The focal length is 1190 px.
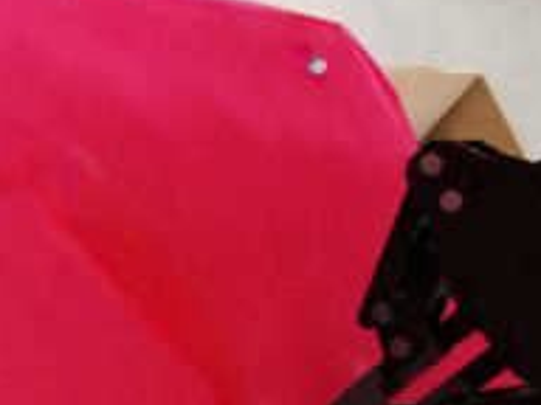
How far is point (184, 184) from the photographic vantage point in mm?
365

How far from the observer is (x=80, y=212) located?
331mm

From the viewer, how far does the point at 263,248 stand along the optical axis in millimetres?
366

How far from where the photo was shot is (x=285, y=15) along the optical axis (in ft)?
1.529

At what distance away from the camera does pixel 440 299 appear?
31.4cm

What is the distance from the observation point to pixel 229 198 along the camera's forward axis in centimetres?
37.3

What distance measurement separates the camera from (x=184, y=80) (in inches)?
15.75

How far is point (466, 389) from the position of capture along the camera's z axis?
0.967ft

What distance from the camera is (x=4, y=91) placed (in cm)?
34.6
